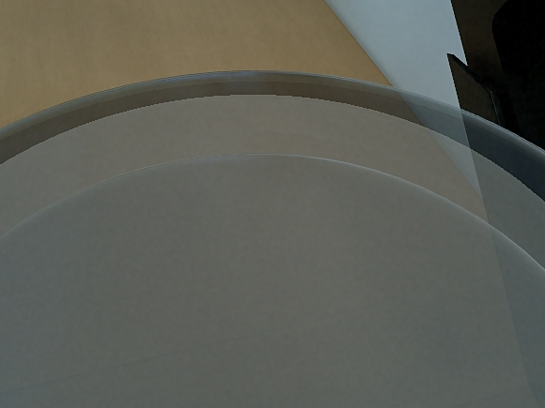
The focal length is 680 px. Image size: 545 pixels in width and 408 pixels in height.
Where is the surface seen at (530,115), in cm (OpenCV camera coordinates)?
(3.0, -1.0, 8.0)

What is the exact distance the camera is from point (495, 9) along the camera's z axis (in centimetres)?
8.5

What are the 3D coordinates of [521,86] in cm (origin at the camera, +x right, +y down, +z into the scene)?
(3.0, -1.4, 8.2)

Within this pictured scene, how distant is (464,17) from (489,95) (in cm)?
1.9

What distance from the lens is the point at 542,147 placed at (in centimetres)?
7.8

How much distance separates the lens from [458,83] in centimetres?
9.2

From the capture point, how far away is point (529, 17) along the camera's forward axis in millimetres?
87

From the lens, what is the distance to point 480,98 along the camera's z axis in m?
0.08

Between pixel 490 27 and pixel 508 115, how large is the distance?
1.3cm

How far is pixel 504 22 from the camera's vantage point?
86 mm

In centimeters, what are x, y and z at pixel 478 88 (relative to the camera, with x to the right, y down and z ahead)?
(2.6, -1.4, 8.5)

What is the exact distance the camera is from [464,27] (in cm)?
9.5

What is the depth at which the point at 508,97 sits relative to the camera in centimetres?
8.1

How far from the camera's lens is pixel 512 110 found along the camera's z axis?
81 mm
